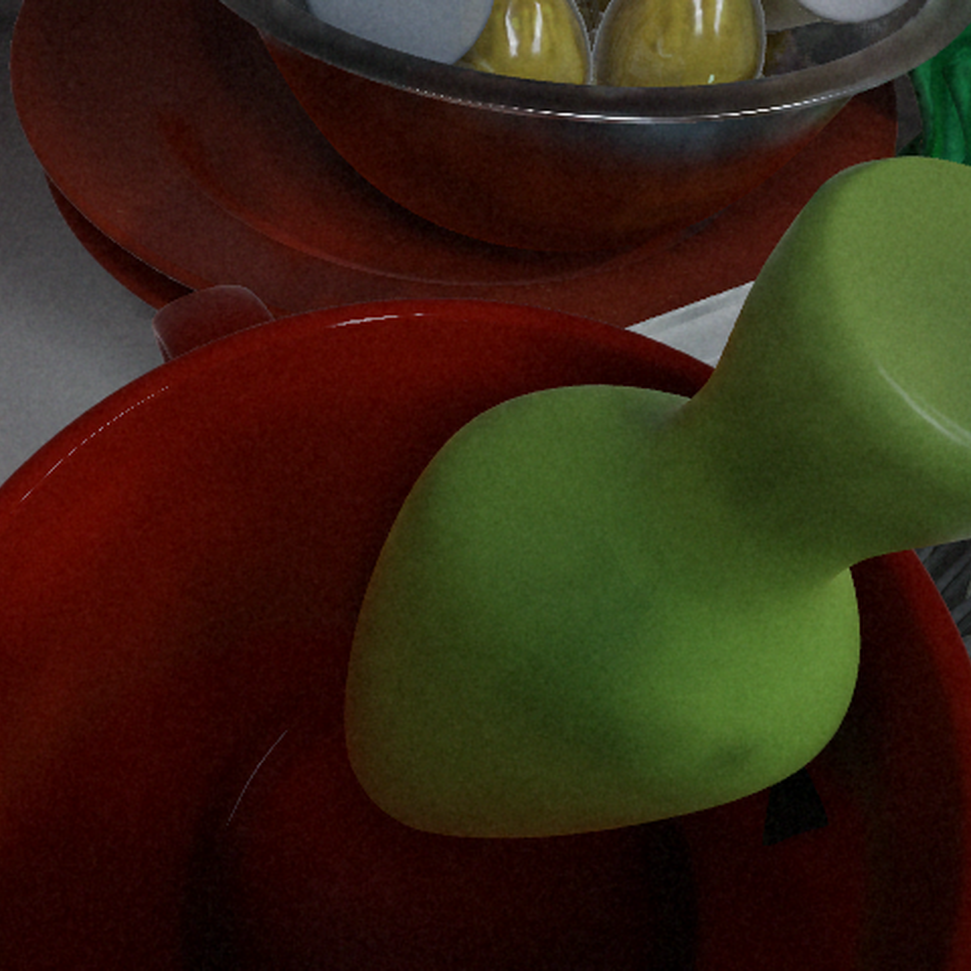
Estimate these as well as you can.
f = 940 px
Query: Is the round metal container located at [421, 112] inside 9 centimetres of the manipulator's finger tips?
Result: Nope
